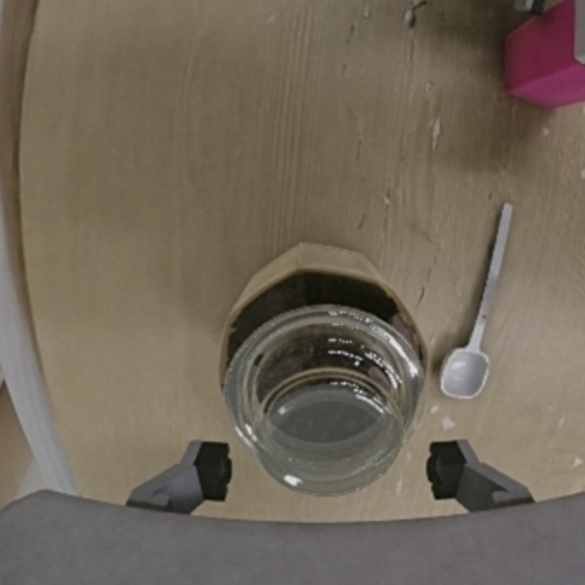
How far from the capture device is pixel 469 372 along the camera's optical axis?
315 millimetres

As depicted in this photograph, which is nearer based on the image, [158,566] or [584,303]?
[158,566]

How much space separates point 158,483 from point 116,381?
262 millimetres

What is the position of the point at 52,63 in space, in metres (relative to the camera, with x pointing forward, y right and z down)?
(0.260, -0.220, -0.212)

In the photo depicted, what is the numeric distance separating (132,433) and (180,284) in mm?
172

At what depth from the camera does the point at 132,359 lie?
13.01 inches

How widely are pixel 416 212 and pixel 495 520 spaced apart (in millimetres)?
247

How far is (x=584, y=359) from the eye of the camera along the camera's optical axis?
1.027ft

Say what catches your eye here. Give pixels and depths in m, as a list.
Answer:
- glass jar lid [333,412]: 0.140 m
- white spoon [459,372]: 0.319 m
- pink container [546,61]: 0.189 m

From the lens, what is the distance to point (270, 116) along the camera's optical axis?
273 millimetres

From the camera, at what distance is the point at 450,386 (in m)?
0.313

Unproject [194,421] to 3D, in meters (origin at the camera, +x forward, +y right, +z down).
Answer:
(0.345, -0.095, 0.122)

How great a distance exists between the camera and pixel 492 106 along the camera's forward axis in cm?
26.0

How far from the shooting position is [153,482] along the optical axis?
110 millimetres

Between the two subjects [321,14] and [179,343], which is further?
[179,343]

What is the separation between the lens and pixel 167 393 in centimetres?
33.8

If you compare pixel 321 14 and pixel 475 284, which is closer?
pixel 321 14

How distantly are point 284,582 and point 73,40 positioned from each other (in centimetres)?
39.8
